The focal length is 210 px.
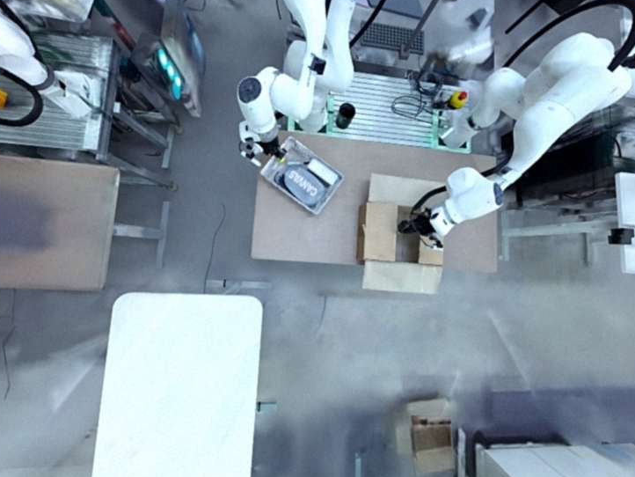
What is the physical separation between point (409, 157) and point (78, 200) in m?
1.586

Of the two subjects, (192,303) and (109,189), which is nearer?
(192,303)

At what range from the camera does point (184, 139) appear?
1737mm

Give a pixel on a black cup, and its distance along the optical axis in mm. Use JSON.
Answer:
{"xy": [346, 113], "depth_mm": 1122}

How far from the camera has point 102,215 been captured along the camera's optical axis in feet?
3.155

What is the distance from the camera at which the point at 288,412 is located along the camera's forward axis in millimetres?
1759

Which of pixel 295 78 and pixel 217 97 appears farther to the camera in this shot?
pixel 217 97

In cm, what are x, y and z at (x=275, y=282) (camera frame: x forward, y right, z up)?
(179.3, -35.7, -36.1)

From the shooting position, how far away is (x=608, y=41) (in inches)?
23.78

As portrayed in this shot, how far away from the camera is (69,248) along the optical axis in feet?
3.069

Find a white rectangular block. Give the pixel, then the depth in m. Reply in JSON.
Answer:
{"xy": [312, 167], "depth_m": 0.898}

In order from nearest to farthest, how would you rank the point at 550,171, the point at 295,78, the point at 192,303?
the point at 295,78
the point at 192,303
the point at 550,171

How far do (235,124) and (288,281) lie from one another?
4.733 ft

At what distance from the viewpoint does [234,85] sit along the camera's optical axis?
1820mm

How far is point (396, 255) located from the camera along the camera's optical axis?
3.278 ft

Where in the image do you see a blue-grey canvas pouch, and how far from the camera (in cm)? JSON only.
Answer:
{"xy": [292, 182], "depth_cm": 89.8}

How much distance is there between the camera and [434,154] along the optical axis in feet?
3.471

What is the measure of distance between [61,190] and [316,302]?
1.670 metres

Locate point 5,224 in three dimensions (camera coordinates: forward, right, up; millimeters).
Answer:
(902, -1403, 65)

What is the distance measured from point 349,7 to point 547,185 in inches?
80.28
